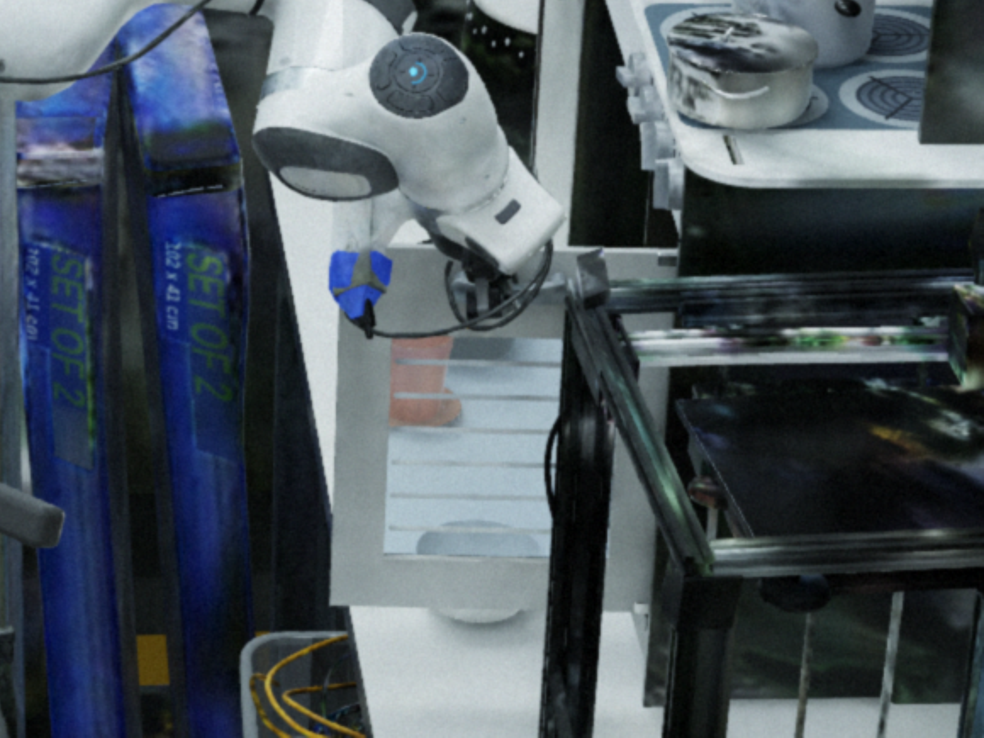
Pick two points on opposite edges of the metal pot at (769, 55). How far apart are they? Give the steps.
Physical size ≈ 12.0 cm
Edge pixels: (668, 43), (817, 43)
Size in pixels = 817 - 668 = 149 px
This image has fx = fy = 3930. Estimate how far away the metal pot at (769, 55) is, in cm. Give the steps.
Depth = focal length · physical size / size in pixels = 3930 · 12.0 / 149 = 316.5 cm
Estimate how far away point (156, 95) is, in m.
4.033
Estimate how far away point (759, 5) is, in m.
3.206
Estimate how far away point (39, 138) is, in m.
3.924
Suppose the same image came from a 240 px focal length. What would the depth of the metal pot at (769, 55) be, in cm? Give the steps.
Depth = focal length · physical size / size in pixels = 240 · 12.0 / 149 = 19.3 cm
